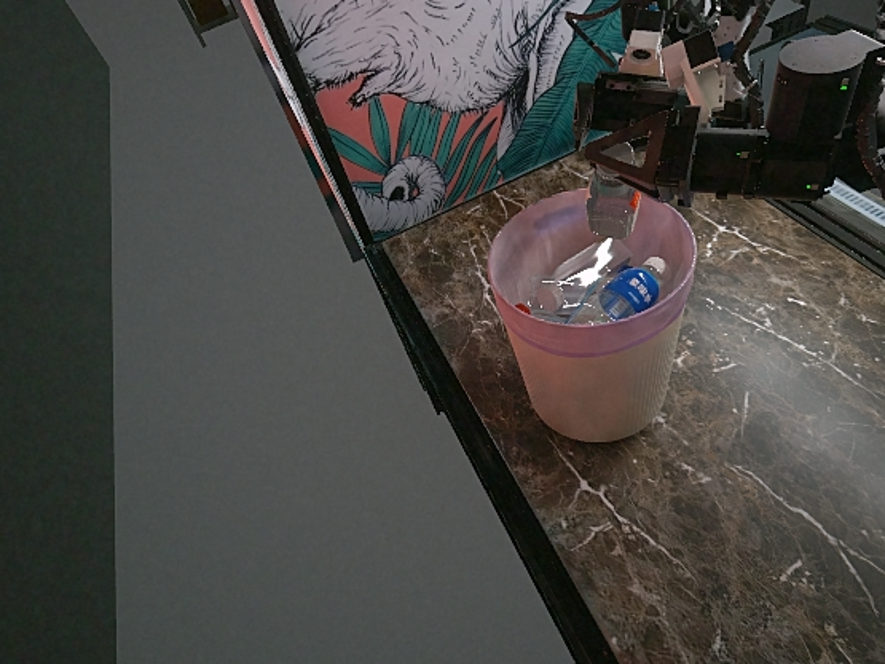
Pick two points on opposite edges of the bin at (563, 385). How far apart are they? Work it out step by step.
Actual size ≈ 20.7 cm
Edge pixels: (524, 383), (670, 373)
Size in pixels = √((670 − 524)² + (383 − 373)²) = 146 px
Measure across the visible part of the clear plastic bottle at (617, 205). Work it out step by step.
Actual size ≈ 6.0 cm
Edge pixels: (585, 197), (637, 210)
Size in pixels = √((637 − 585)² + (210 − 197)²) = 54 px
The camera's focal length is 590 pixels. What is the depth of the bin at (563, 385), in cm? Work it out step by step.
Distance from the camera = focal length × actual size ÷ size in pixels = 590 × 20.7 ÷ 146 = 83.7 cm
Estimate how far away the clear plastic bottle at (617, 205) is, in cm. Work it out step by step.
Distance from the camera = focal length × actual size ÷ size in pixels = 590 × 6.0 ÷ 54 = 65.6 cm
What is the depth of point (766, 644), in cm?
70.1
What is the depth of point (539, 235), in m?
0.871
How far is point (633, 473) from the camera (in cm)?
87.0
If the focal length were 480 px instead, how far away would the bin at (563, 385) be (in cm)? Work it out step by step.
Distance from the camera = focal length × actual size ÷ size in pixels = 480 × 20.7 ÷ 146 = 68.1 cm
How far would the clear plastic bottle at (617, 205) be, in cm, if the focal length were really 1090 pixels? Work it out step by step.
Distance from the camera = focal length × actual size ÷ size in pixels = 1090 × 6.0 ÷ 54 = 121.1 cm
